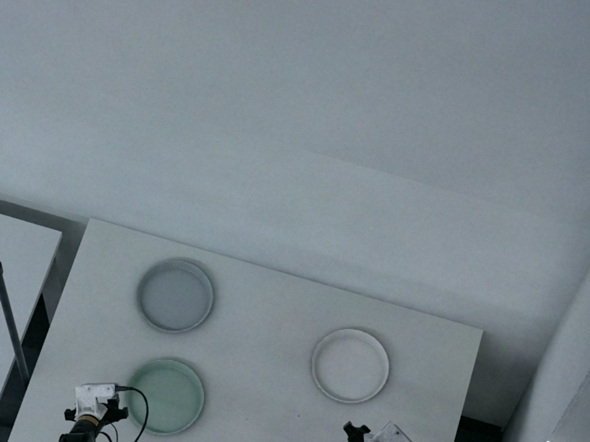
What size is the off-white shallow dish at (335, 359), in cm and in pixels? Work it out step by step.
Real size ≈ 18.3 cm
Opposite edges: (323, 338), (377, 393)
Apparent size = √((377 - 323)² + (393 - 338)²) = 77 px
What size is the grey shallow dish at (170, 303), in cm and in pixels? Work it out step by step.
Real size ≈ 18.5 cm
Opposite edges: (135, 296), (213, 296)
Apparent size = 213 - 135 = 78 px
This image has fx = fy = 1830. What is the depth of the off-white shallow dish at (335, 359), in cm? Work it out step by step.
Depth = focal length · real size / apparent size = 1830 · 18.3 / 77 = 434.9 cm
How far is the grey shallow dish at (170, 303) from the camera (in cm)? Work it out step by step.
Depth = focal length · real size / apparent size = 1830 · 18.5 / 78 = 434.0 cm
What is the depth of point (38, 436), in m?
4.270
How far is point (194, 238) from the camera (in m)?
4.431
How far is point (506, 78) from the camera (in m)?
3.316
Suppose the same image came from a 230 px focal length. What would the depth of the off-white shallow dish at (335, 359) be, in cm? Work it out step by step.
Depth = focal length · real size / apparent size = 230 · 18.3 / 77 = 54.7 cm
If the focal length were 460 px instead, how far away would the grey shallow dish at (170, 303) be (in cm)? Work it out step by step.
Depth = focal length · real size / apparent size = 460 · 18.5 / 78 = 109.1 cm
